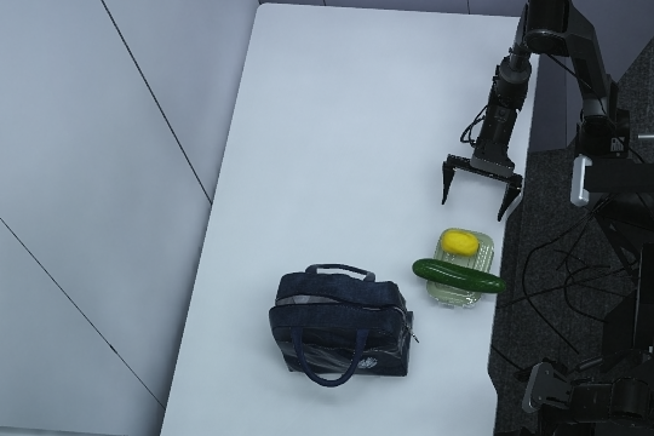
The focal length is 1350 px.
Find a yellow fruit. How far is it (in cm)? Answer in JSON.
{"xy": [465, 246], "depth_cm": 243.7}
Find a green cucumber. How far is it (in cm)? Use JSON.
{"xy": [437, 275], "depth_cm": 242.0}
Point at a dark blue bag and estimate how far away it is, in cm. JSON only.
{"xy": [374, 314], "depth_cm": 232.2}
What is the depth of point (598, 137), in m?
2.49
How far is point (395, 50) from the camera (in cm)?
275.9
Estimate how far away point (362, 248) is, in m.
2.57
